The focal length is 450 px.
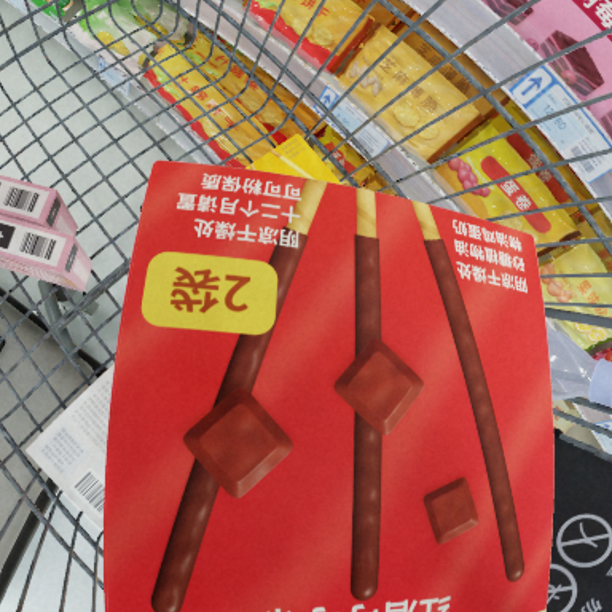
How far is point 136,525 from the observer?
0.054 meters

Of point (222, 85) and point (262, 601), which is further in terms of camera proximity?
point (222, 85)

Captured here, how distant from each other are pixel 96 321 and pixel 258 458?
2.471 ft

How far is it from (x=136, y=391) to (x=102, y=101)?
0.969 metres

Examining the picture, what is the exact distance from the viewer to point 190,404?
2.43 inches

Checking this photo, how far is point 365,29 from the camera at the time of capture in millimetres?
418

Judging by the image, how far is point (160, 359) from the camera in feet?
0.206

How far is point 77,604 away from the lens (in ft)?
1.956

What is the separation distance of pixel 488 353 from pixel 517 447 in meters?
0.018

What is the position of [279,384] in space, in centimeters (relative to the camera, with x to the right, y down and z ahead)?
(-0.4, 1.2, 6.6)

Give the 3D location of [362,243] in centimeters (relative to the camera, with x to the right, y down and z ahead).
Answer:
(1.0, -1.1, 7.8)

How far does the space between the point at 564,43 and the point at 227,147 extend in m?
0.472

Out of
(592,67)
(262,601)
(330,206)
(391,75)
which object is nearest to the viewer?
(262,601)

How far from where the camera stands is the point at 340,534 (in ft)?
0.197

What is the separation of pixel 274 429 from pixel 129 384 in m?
0.022

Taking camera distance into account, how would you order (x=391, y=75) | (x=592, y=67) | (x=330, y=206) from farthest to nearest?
(x=391, y=75) → (x=592, y=67) → (x=330, y=206)

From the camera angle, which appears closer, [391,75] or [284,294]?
[284,294]

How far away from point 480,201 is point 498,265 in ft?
1.285

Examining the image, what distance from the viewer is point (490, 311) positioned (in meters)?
0.080

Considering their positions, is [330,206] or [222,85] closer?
[330,206]

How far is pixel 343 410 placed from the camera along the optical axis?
6.7 centimetres

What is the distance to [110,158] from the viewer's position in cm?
79.2

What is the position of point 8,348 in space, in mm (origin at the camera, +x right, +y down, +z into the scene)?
(-392, 39, 497)
